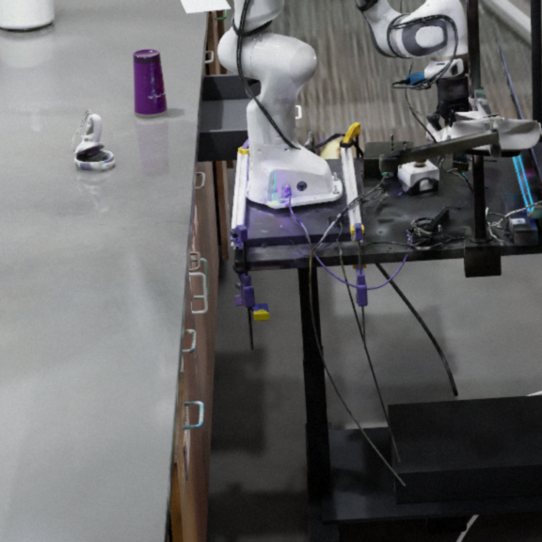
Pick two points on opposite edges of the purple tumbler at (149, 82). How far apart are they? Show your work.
Real size ≈ 17.2 cm
Edge pixels: (149, 49), (150, 118)
Size in pixels = √((150 - 149)² + (118 - 49)²) = 69 px
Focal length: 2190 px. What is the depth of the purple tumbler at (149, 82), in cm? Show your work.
Distance from the camera = focal length × real size / size in pixels = 2190 × 17.2 / 69 = 545.9 cm
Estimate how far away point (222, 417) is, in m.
5.952
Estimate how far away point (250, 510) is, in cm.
547.3
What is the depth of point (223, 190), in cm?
666.0
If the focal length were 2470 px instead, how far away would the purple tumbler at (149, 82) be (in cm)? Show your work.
Distance from the camera = focal length × real size / size in pixels = 2470 × 17.2 / 69 = 615.7 cm
